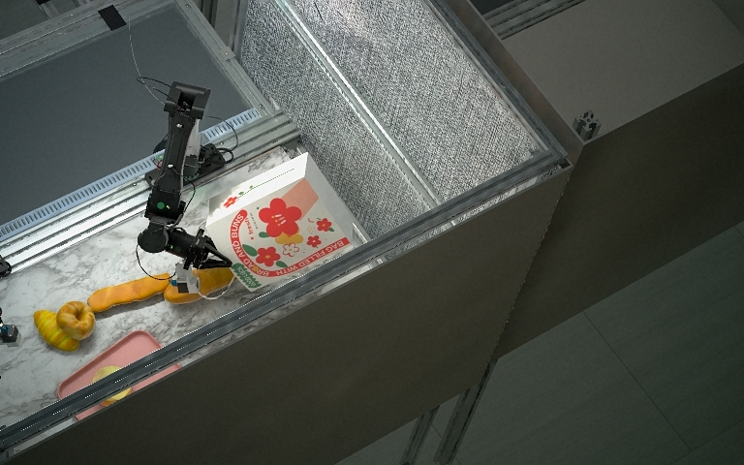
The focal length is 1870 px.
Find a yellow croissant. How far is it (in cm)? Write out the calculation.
Pixel: (48, 322)
Edge pixels: (37, 310), (70, 351)
Size in pixels = √((70 - 37)² + (351 - 310)²) = 53 px
True size ≈ 12.6 cm
Depth = focal length × true size / size in pixels = 1870 × 12.6 / 53 = 444.6 cm
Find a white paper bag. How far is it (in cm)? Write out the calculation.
Pixel: (244, 222)
Edge pixels: (241, 183), (284, 276)
Size in pixels = √((284 - 241)² + (276 - 183)²) = 102 px
True size ≈ 23.6 cm
Depth = focal length × true size / size in pixels = 1870 × 23.6 / 102 = 432.7 cm
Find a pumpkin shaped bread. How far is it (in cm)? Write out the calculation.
Pixel: (81, 314)
Edge pixels: (63, 305), (91, 333)
Size in pixels = √((91 - 63)² + (333 - 305)²) = 40 px
True size ≈ 9.1 cm
Depth = focal length × true size / size in pixels = 1870 × 9.1 / 40 = 425.4 cm
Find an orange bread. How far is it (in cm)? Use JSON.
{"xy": [151, 288], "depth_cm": 442.1}
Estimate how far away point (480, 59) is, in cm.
378.0
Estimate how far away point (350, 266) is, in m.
3.487
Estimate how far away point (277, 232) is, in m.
4.250
